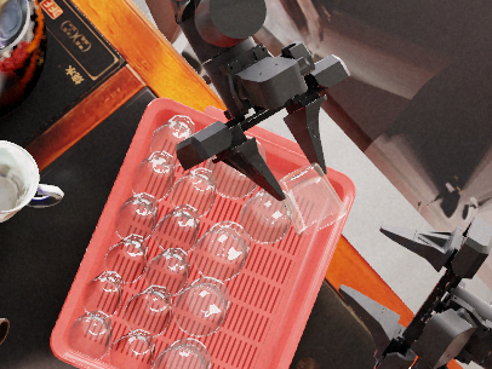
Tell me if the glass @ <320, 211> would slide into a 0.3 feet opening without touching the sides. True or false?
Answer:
True.
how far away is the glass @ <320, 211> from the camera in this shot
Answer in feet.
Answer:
I'd estimate 12 feet.
